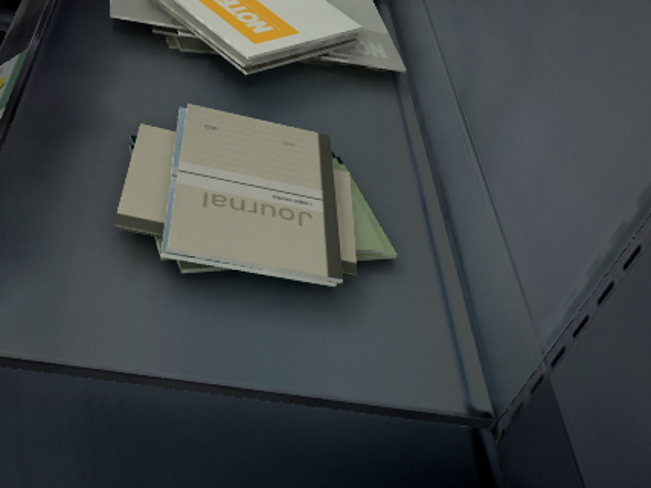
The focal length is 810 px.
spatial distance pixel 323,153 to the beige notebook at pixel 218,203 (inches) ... 4.1
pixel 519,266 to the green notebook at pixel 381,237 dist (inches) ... 3.8
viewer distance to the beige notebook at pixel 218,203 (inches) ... 19.4
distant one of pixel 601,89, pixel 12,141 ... pixel 12,141
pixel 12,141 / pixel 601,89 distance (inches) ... 14.1
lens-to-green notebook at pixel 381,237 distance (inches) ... 21.4
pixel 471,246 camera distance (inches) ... 22.1
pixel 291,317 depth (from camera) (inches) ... 18.9
